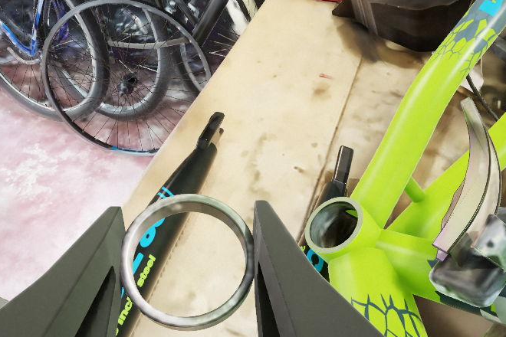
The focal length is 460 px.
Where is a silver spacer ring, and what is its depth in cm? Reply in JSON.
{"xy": [241, 292], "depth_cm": 11.0}
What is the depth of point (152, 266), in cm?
30.9
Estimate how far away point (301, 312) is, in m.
0.07
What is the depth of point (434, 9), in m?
0.41
